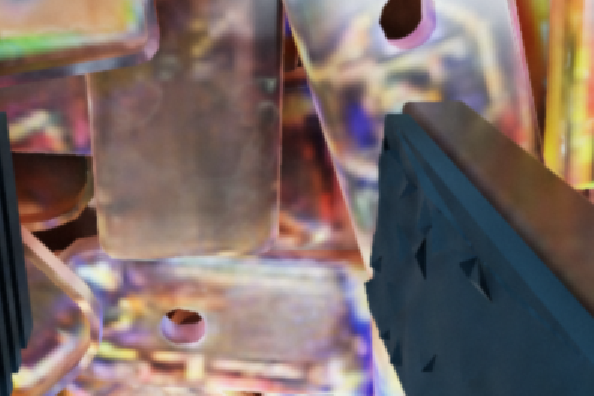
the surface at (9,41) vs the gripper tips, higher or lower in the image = higher
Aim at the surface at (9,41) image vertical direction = up
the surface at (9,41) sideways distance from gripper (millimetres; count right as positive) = -21
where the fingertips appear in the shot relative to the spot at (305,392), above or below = above
